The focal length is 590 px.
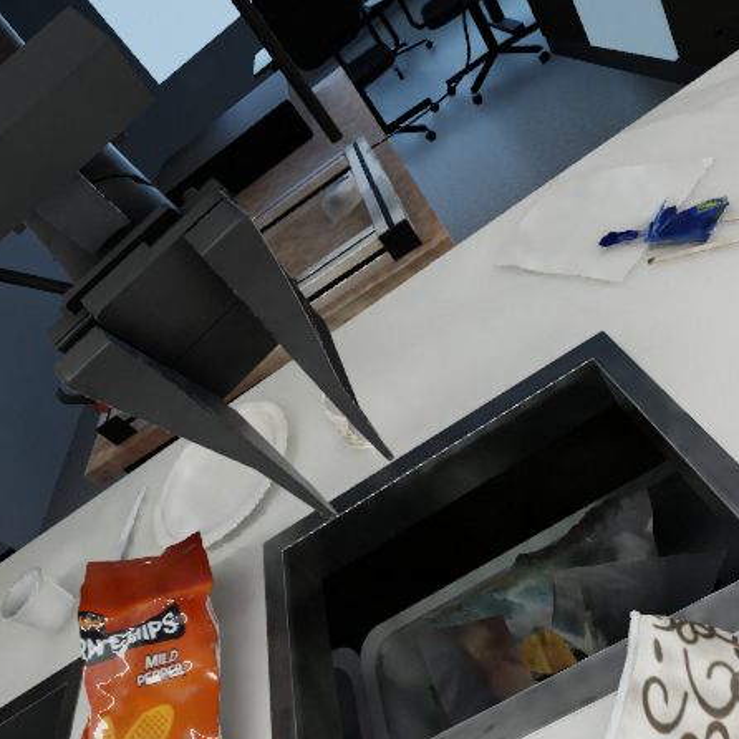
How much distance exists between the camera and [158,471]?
61.2 centimetres

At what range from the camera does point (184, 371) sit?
0.244m

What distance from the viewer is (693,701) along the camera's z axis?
0.715 feet

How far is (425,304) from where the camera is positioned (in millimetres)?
533

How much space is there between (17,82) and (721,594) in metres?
0.328

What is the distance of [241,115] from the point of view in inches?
55.96

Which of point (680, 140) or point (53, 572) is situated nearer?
point (680, 140)

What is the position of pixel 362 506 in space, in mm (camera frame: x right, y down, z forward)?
(-7, 95, 422)

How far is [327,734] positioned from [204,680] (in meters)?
0.080

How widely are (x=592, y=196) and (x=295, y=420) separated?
31.8cm

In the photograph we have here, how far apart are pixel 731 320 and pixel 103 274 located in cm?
33.6

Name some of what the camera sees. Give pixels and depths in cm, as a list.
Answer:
- white paper napkin (557, 247): 47.2 cm
- small blue wrapper (703, 221): 40.0 cm
- small plastic cup (40, 597): 51.3 cm

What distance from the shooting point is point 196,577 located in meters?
0.379

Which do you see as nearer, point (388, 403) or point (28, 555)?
point (388, 403)

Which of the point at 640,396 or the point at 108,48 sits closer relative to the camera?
the point at 108,48

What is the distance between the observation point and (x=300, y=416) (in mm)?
530

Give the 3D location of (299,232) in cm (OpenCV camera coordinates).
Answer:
(-12.0, -22.9, 95.3)

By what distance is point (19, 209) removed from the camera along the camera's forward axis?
174 mm
